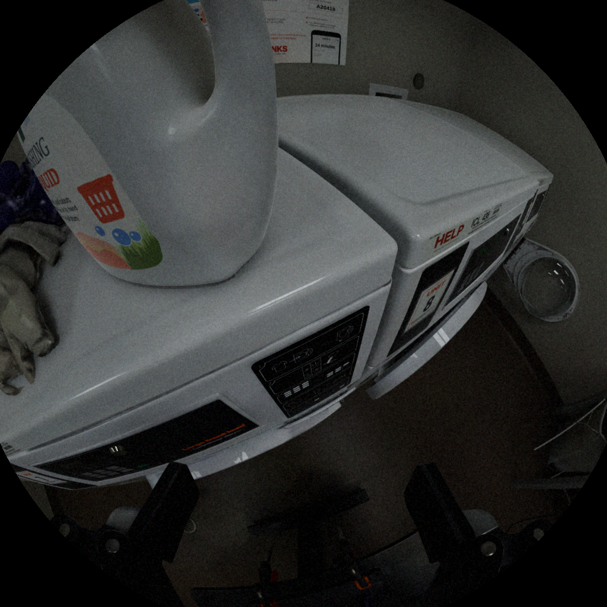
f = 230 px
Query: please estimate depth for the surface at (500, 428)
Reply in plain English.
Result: The camera is separated from the surface at (500, 428) by 96.6 centimetres.
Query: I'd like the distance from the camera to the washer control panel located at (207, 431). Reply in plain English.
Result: Seen from the camera, the washer control panel located at (207, 431) lies at a depth of 20.9 centimetres.
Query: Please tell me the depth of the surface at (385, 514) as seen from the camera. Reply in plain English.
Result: The distance from the camera to the surface at (385, 514) is 79.2 centimetres.
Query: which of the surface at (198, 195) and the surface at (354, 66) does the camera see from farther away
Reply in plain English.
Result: Between the surface at (354, 66) and the surface at (198, 195), the one that lies farther from the camera is the surface at (354, 66).
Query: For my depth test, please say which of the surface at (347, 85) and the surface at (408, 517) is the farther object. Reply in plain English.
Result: As for the surface at (347, 85) and the surface at (408, 517), the farther away is the surface at (408, 517).
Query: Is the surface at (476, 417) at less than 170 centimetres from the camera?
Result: Yes
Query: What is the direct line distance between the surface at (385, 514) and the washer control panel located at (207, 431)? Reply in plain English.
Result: distance from the surface at (385, 514) to the washer control panel located at (207, 431) is roughly 125.5 centimetres
